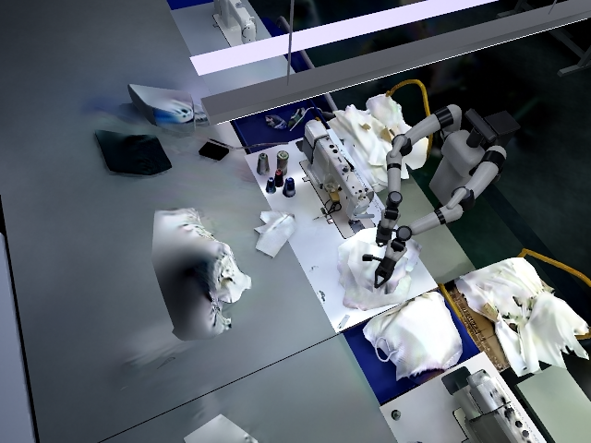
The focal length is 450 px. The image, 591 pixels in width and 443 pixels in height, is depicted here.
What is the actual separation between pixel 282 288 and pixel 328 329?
0.904ft

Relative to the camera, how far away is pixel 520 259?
7.456 feet

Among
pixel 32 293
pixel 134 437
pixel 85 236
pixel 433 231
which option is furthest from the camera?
pixel 433 231

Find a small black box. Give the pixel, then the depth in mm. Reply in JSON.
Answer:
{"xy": [211, 149], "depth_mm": 2385}

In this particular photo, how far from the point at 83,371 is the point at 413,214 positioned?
1862 mm

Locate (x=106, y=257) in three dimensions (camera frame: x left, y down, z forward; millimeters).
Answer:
(862, 167, 2051)

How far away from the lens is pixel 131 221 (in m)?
2.16

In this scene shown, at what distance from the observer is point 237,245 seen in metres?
2.13

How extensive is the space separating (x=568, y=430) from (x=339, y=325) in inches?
46.50

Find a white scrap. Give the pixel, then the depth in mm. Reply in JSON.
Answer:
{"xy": [283, 228], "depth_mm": 2171}

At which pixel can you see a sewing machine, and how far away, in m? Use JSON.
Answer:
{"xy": [327, 165], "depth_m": 2.198}

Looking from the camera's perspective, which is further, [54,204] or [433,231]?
[433,231]

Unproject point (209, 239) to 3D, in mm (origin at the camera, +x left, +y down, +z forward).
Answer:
(395, 82, 2053)

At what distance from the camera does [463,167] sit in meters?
2.05

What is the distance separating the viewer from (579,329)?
2041mm

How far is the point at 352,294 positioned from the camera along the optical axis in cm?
201.9

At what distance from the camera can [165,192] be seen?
2.26m

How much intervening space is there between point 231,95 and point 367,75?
0.33 meters

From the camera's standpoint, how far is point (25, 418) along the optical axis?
1682 millimetres

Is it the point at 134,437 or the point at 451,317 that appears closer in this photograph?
the point at 134,437
